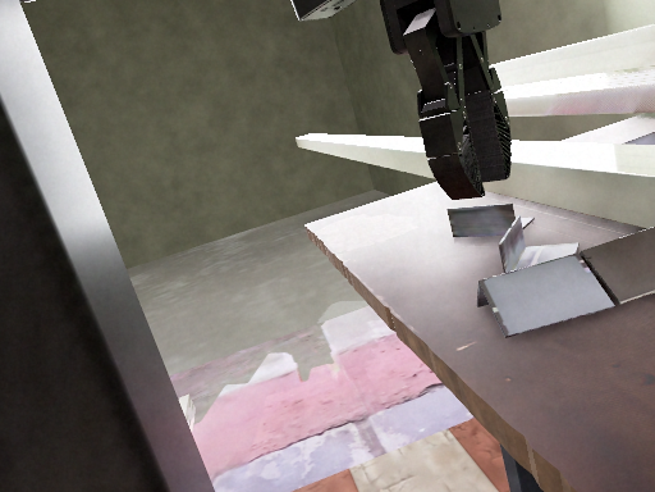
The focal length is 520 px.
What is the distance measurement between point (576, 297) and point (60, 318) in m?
0.303

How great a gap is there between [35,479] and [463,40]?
435mm

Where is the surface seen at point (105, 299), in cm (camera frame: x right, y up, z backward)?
(-16.0, -3.8, -37.3)

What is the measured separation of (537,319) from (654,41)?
83.8 cm

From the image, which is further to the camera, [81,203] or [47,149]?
[81,203]

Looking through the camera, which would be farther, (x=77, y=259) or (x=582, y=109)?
(x=582, y=109)

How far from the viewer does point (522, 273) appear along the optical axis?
0.285 metres

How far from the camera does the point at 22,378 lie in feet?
1.071

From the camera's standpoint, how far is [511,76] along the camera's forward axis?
53.75 inches

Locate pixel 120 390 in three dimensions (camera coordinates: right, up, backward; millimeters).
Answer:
(-140, -97, -349)

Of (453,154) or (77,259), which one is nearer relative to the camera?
(77,259)

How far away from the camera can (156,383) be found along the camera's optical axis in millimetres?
434

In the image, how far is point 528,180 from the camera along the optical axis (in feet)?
1.532

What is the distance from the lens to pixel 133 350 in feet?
1.312

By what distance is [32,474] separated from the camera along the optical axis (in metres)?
0.341

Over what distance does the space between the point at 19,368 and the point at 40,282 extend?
0.190 feet

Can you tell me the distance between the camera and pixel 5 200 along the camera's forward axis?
0.304m
